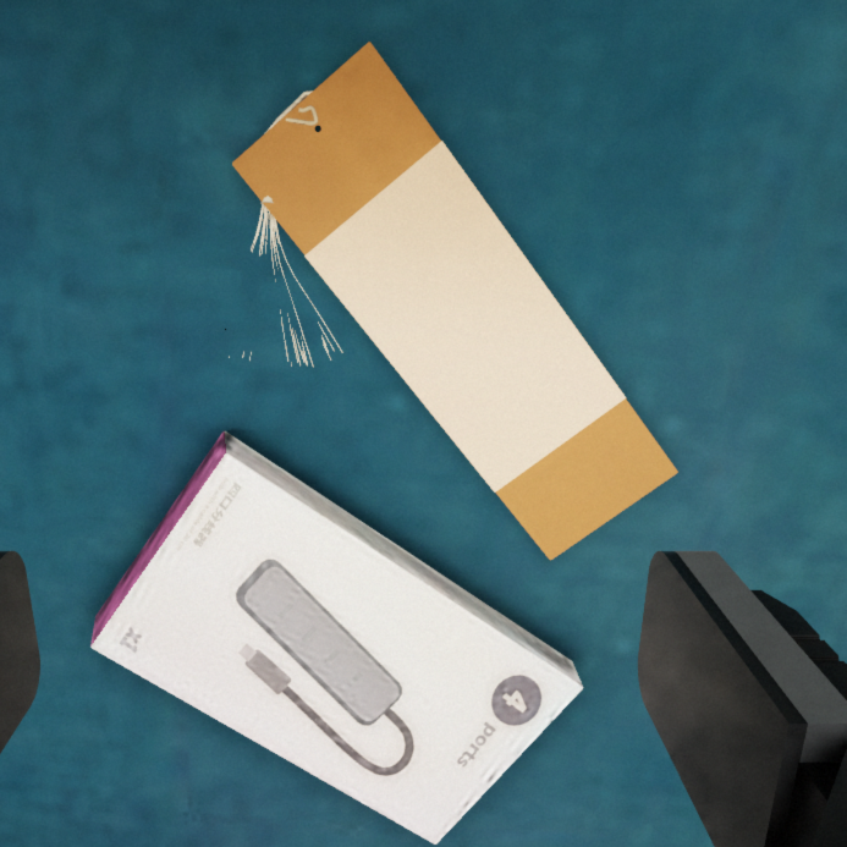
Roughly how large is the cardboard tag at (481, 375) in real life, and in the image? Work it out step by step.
Actual size ~ 21.4 cm
Edge pixels: (287, 108), (594, 530)
Size in the image = sqrt((594 - 287)**2 + (530 - 108)**2) = 522 px
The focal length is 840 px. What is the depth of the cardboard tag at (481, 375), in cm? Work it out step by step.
Distance from the camera = focal length * actual size / size in the image = 840 * 21.4 / 522 = 34.4 cm
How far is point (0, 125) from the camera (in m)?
0.315
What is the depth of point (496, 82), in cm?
31.3
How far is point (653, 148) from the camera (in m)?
0.321
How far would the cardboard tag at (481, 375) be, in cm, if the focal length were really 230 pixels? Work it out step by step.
Distance from the camera = focal length * actual size / size in the image = 230 * 21.4 / 522 = 9.4 cm
